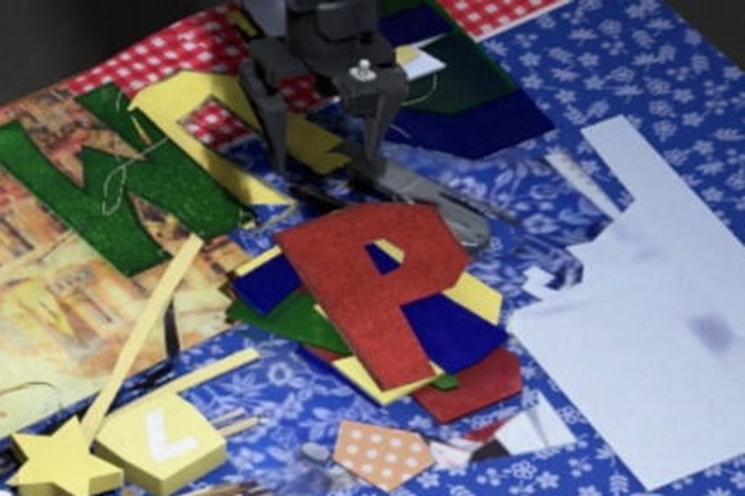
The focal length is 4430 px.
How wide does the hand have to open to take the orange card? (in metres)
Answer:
0.07
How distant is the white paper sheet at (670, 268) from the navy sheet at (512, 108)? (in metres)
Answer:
0.22
